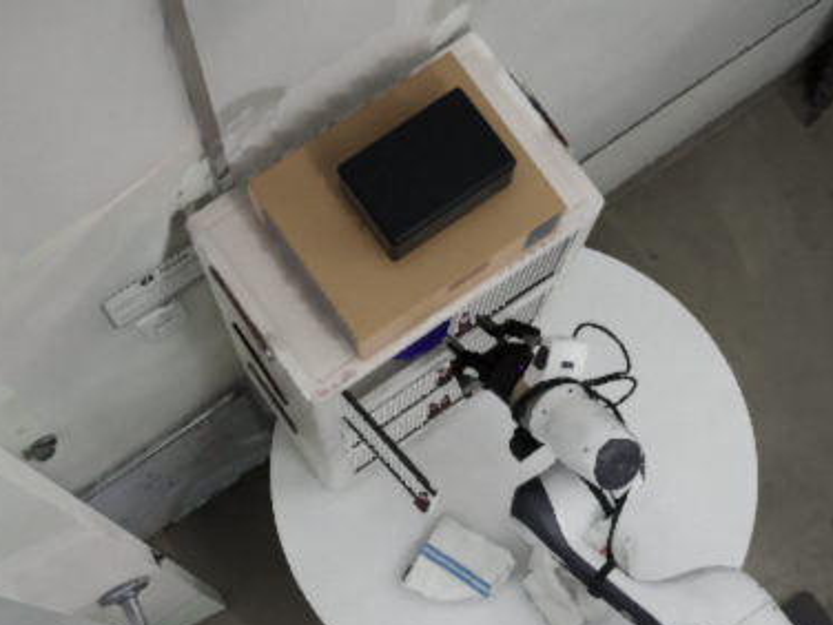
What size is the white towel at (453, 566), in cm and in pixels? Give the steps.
Actual size ~ 15.4 cm
Edges: (423, 548), (495, 591)
Size in the image = sqrt((495 - 423)**2 + (591 - 548)**2) = 84 px
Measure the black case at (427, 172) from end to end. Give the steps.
Actual size ~ 18.9 cm
Edges: (359, 219), (492, 128)
Size in the image = sqrt((492 - 359)**2 + (219 - 128)**2) = 161 px
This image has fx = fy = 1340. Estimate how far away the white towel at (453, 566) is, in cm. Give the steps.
Distance from the camera = focal length * actual size / size in the image = 1340 * 15.4 / 84 = 245.7 cm
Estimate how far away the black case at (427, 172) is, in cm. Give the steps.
Distance from the camera = focal length * actual size / size in the image = 1340 * 18.9 / 161 = 157.3 cm
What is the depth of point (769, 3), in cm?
265.4
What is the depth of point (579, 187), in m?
1.750
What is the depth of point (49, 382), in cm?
203.3
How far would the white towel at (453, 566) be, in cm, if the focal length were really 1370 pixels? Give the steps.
Distance from the camera = focal length * actual size / size in the image = 1370 * 15.4 / 84 = 251.2 cm
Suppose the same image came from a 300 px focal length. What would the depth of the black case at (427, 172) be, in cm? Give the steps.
Distance from the camera = focal length * actual size / size in the image = 300 * 18.9 / 161 = 35.2 cm
